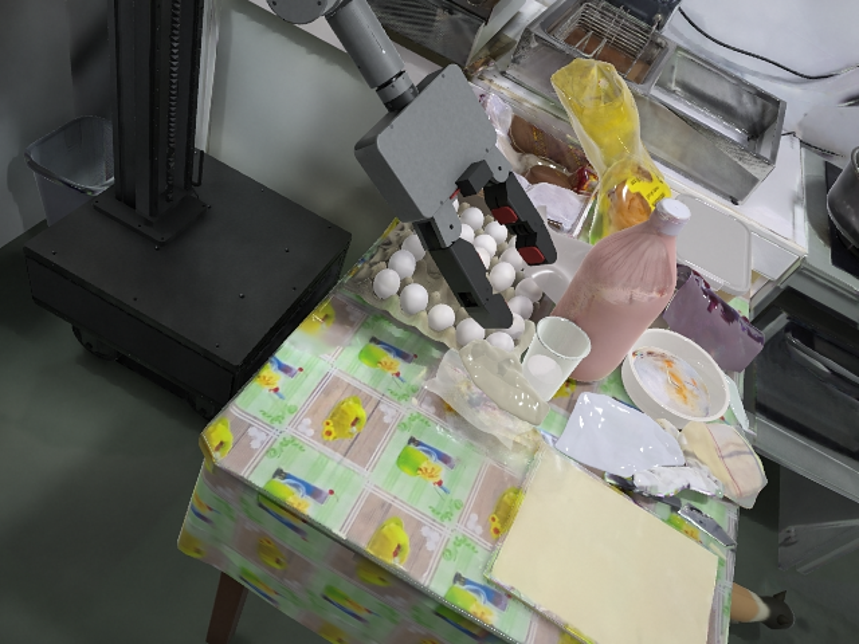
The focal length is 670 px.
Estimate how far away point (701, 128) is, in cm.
128.0
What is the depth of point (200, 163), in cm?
152.2
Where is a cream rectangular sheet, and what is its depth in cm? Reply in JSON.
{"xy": [666, 582], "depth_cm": 86.6}
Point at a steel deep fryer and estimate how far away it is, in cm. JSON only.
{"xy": [754, 113], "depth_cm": 153.7}
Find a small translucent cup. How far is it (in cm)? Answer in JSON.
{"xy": [567, 345], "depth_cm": 99.7}
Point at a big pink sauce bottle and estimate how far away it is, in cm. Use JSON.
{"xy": [642, 286], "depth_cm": 89.7}
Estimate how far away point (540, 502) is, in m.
0.884
